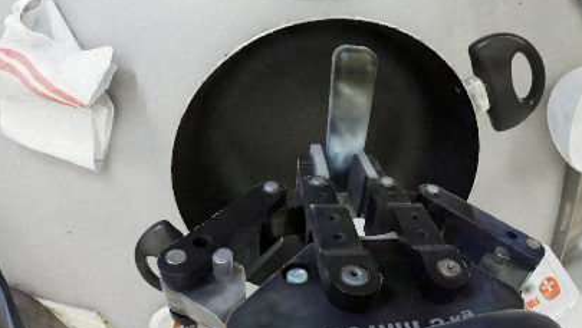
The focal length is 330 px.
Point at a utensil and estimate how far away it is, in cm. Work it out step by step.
Location: (347, 121)
Edges: (327, 123), (367, 126)
Apparent size = sqrt((367 - 327)**2 + (126 - 123)**2) = 40 px
Actual size ~ 1.9 cm
Depth = focal length * actual size / apparent size = 330 * 1.9 / 40 = 15.7 cm
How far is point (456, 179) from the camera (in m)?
0.261
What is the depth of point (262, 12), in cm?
28.6
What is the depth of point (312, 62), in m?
0.301
